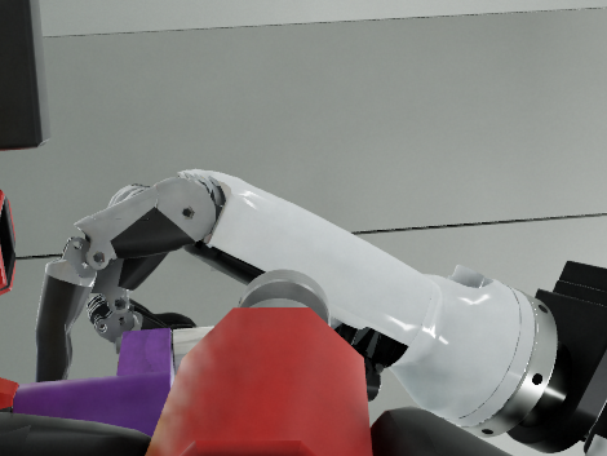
What depth does the camera see the surface at (131, 140) at?

About 199 centimetres.

Is the surface at (102, 94) less than 400 centimetres from the camera?

Yes.

distance from the surface at (208, 363) to the surface at (70, 208)?

That's roughly 195 centimetres.

The surface at (70, 208) and the surface at (606, 279): which of them is farther from the lens?

The surface at (70, 208) is further.

Does the surface at (38, 265) appear closer to the camera than the surface at (240, 353) in this picture?

No.

What's the distance from my viewpoint to the surface at (208, 363)?

Maybe 10 centimetres.

Checking: how far is the surface at (606, 279) from the surface at (240, 353)?

~29 centimetres

Roughly how far is the surface at (131, 140) from the surface at (102, 94) in the actual scene?

About 11 centimetres.

